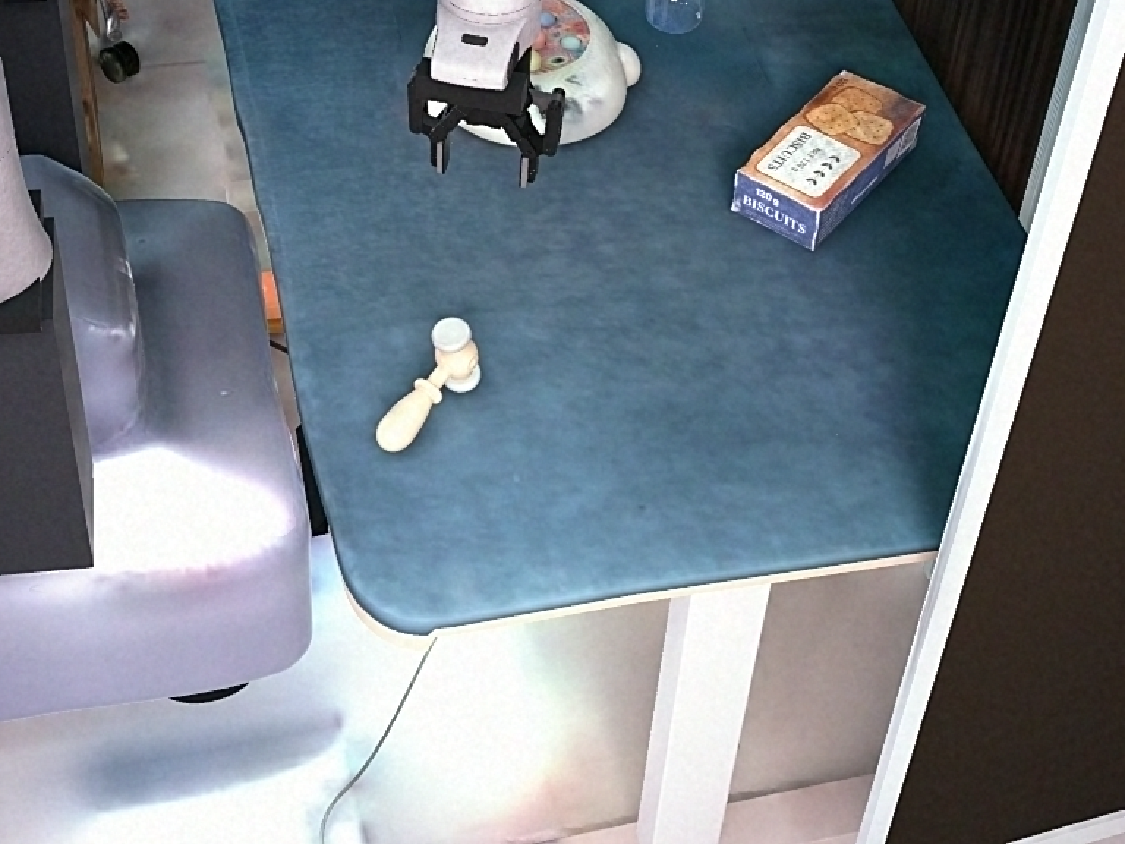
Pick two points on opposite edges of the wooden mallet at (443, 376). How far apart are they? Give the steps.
True size: about 11.7 cm
Edge pixels: (402, 449), (470, 330)
Size in pixels = sqrt((470 - 402)^2 + (449 - 330)^2) = 137 px
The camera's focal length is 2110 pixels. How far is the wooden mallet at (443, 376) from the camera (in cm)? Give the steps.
Depth = focal length * true size / size in pixels = 2110 * 11.7 / 137 = 180.2 cm
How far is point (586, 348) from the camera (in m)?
1.917
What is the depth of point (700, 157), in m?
2.111
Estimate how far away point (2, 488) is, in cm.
205.7
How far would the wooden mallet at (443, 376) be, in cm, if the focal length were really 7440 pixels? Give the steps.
Depth = focal length * true size / size in pixels = 7440 * 11.7 / 137 = 635.4 cm
